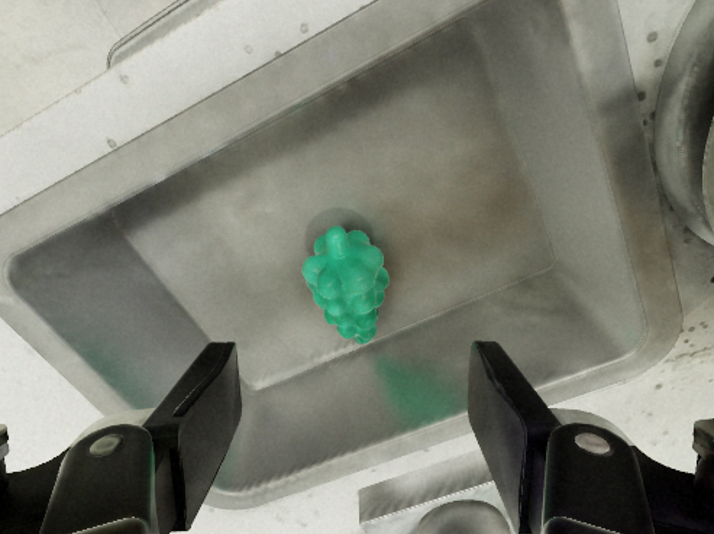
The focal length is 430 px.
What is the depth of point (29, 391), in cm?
20.0
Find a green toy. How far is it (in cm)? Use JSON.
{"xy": [351, 278], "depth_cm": 20.4}
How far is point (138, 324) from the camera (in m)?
0.224
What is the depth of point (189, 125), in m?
0.145
